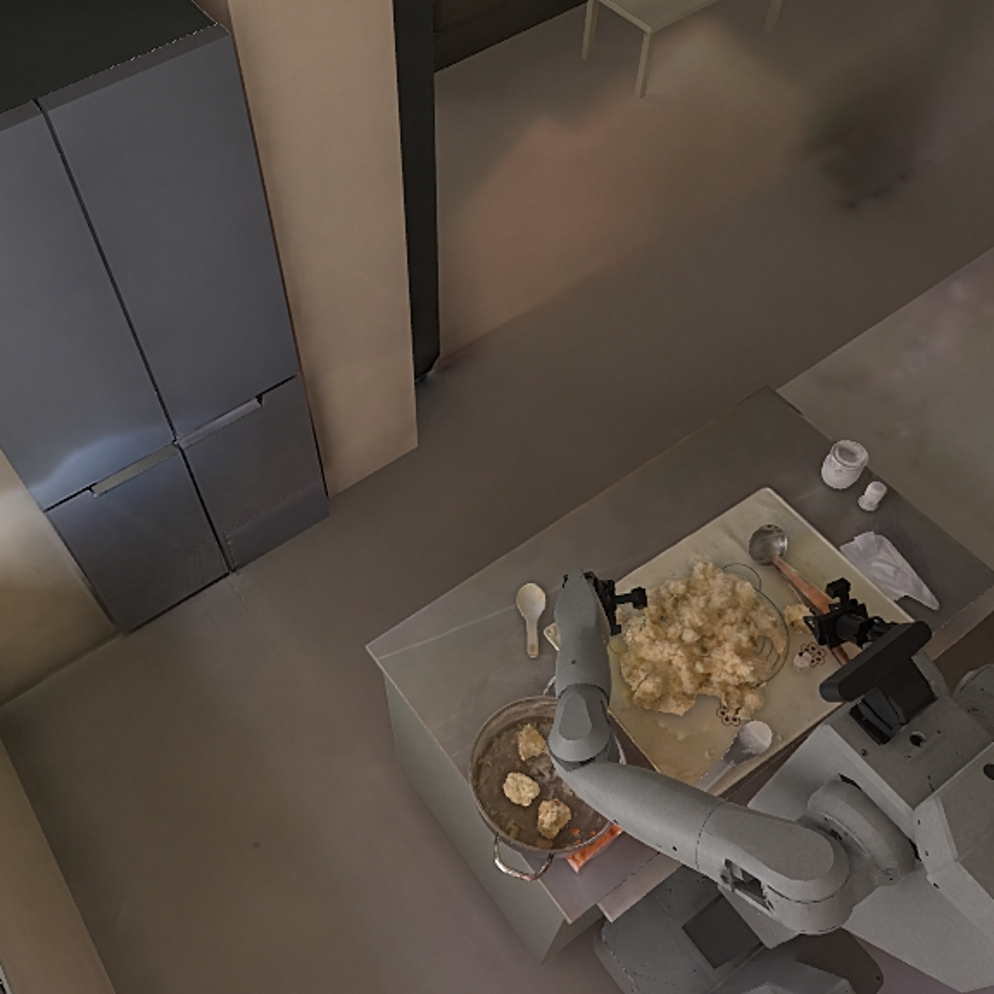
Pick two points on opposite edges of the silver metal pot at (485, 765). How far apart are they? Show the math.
Real size ≈ 31.7 cm
Edges: (500, 707), (560, 857)
Apparent size = √((560 − 500)² + (857 − 707)²) = 162 px
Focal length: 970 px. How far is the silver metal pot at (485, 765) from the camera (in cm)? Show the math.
Depth = focal length × real size / apparent size = 970 × 31.7 / 162 = 189.8 cm
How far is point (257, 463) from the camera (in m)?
3.073
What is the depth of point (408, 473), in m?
3.651
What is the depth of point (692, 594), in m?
2.237
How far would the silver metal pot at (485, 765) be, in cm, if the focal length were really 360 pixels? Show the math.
Depth = focal length × real size / apparent size = 360 × 31.7 / 162 = 70.4 cm
